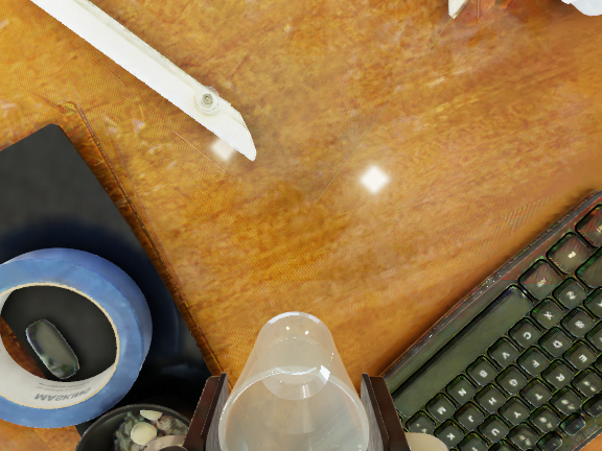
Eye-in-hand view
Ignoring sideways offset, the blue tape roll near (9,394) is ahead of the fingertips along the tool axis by 7.0 cm.
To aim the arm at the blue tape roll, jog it 17.1 cm to the left and 5.0 cm down.
